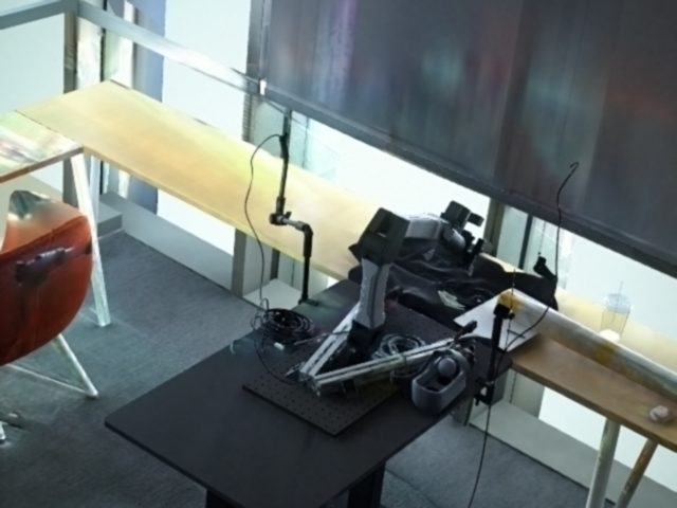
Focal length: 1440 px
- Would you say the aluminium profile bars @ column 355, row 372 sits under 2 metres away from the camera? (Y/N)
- N.
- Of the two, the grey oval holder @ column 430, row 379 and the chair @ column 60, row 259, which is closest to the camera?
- The grey oval holder.
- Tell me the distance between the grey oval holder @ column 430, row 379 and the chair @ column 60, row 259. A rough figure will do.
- 1.4 metres.
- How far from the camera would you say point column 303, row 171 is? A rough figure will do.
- 4.9 metres.
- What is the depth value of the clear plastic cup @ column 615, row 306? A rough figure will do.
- 4.1 metres.
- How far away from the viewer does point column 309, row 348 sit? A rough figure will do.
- 3.9 metres.
